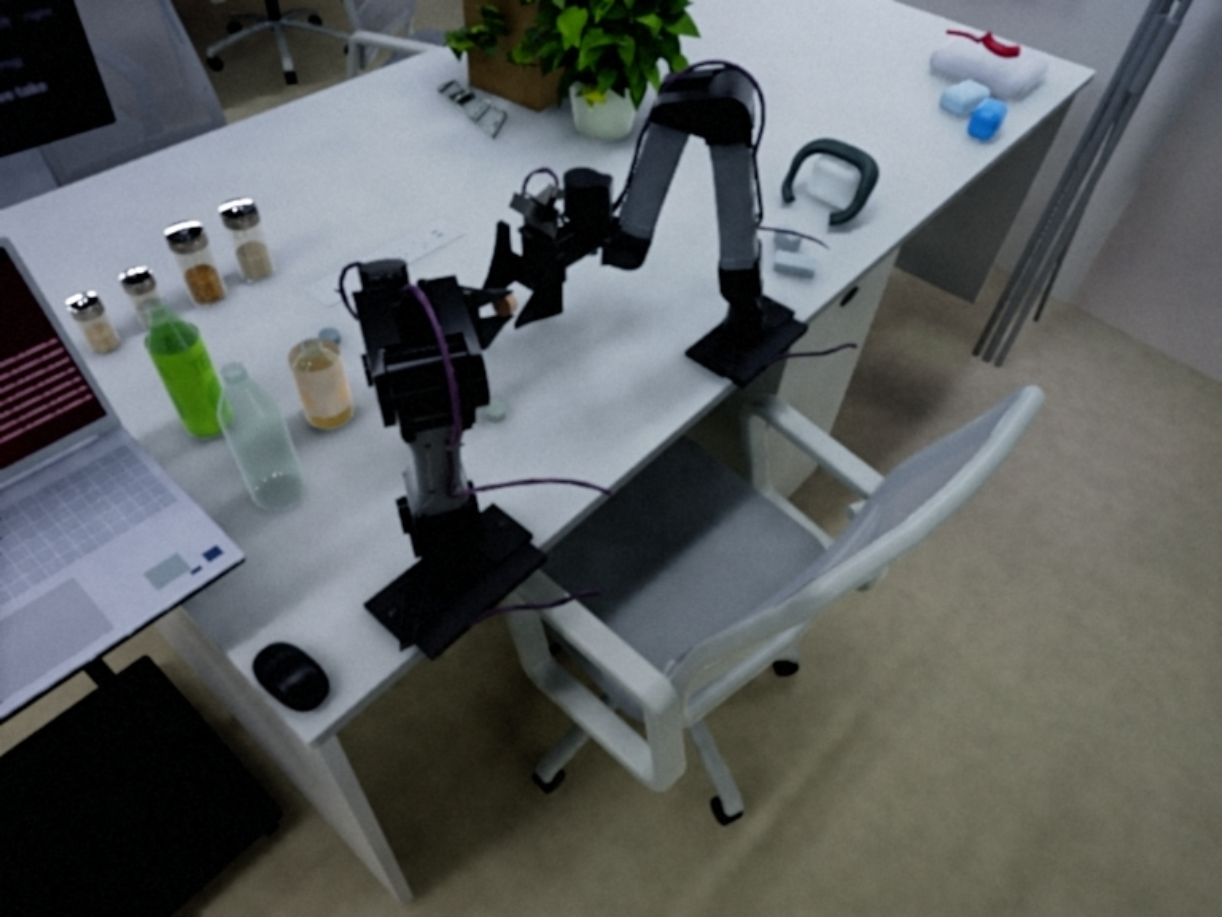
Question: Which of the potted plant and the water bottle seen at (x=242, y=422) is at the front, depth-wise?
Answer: The water bottle, it seems.

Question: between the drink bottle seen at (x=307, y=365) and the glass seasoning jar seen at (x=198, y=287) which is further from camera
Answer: I think the glass seasoning jar.

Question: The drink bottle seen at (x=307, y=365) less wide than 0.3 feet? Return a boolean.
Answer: True

